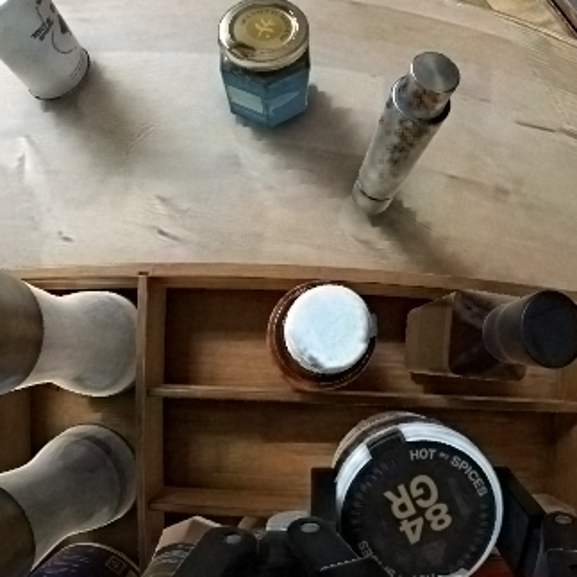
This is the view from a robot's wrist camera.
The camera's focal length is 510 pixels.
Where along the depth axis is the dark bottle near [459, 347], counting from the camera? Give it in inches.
8.2 in
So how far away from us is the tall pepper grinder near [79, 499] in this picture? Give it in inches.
8.7 in
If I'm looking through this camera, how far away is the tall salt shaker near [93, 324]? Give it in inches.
9.4 in
